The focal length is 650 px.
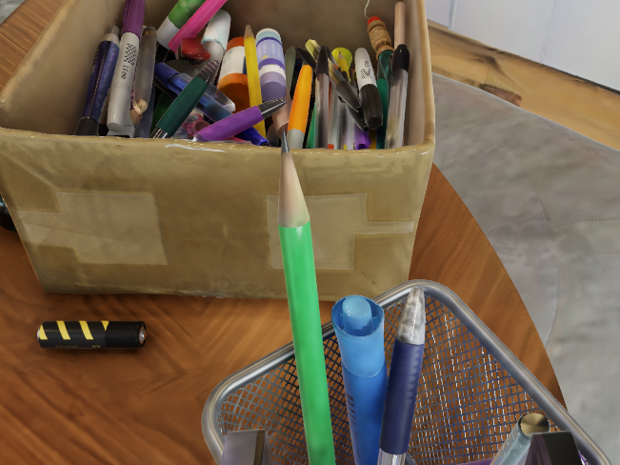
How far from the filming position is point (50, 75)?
343 millimetres

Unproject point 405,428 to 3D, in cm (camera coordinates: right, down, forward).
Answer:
(3.2, 6.5, 21.6)

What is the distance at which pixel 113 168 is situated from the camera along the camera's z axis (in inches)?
11.45

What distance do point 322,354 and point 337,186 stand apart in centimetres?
10.5

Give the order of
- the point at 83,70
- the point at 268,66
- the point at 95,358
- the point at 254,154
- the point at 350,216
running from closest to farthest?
the point at 254,154, the point at 350,216, the point at 95,358, the point at 83,70, the point at 268,66

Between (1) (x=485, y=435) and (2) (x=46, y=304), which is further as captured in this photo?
(2) (x=46, y=304)

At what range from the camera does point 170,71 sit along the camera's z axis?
40.6cm

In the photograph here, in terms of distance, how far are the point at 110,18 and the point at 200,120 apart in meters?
0.109

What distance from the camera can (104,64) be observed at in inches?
15.38

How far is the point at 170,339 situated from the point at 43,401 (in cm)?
6.3

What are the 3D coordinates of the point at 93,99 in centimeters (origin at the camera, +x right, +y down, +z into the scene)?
(-12.1, -7.5, 37.4)

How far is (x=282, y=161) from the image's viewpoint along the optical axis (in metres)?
0.177

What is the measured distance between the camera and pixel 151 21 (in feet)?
1.613

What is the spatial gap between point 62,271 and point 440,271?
0.204 metres

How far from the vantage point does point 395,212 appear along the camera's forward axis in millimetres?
304

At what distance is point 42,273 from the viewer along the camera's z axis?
0.348m

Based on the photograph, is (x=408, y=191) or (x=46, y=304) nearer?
(x=408, y=191)

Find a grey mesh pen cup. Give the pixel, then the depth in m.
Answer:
(558, 417), 0.198 m
